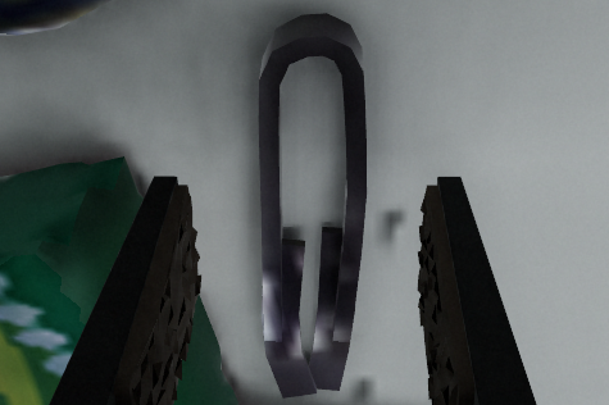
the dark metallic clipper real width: 2.2 centimeters
